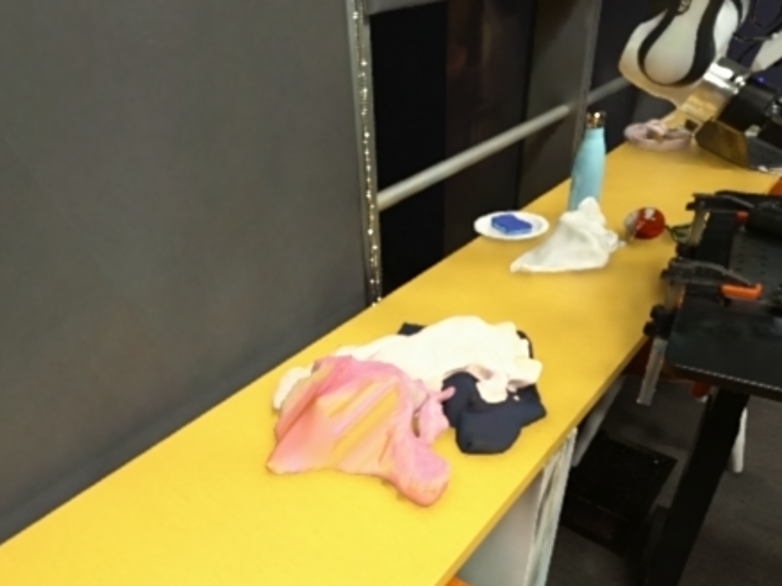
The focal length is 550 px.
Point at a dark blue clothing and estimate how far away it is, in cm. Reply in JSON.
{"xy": [475, 415], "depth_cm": 79.0}
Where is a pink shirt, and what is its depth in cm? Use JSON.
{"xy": [352, 413], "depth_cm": 76.6}
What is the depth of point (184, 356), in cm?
90.8
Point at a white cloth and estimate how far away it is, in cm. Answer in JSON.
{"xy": [590, 247], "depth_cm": 115.6}
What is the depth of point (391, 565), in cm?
63.9
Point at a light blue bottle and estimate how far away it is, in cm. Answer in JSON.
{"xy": [588, 159], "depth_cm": 125.9}
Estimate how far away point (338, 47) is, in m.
0.930
